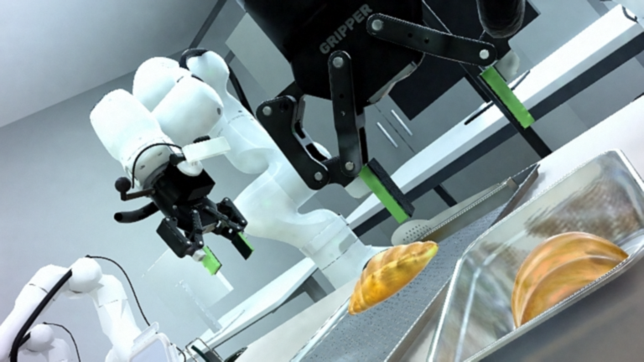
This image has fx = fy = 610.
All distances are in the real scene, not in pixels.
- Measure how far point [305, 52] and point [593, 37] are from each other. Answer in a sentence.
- The Euclidean distance from point [305, 52] to point [593, 37] measures 134 cm.
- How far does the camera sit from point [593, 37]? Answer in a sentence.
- The photo places point [593, 37] at a depth of 147 cm.
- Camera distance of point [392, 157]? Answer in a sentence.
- The distance from the camera to point [392, 157] is 283 cm.
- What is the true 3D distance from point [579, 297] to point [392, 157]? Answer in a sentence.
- Measured point to point, point [579, 297] and point [392, 157] are 260 cm apart.
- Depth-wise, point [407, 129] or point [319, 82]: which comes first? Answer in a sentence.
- Of point [319, 82] and point [407, 129], the one nearer the lens is point [319, 82].
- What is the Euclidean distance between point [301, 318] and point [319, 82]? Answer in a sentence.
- The distance of point [301, 318] from point [319, 82] is about 86 cm.
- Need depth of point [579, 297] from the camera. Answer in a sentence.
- The distance from the camera to point [579, 297] is 24 cm.
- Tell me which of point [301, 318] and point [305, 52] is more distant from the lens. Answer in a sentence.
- Depth comparison of point [301, 318] and point [305, 52]: the farther is point [301, 318].
